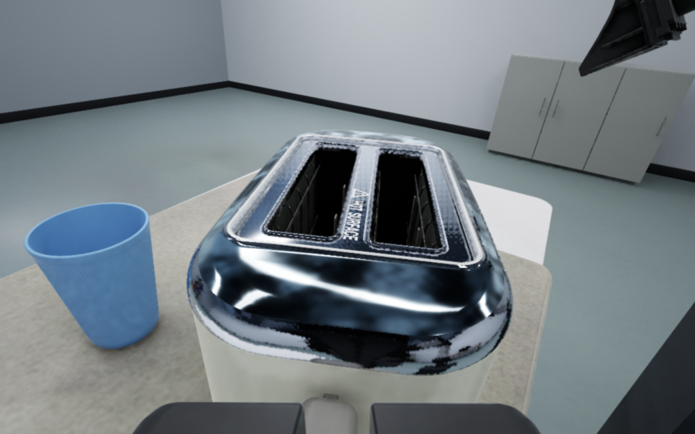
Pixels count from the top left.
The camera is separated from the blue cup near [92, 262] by 25.2cm.
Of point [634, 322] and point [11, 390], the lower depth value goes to point [11, 390].
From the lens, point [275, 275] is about 14.3cm away.
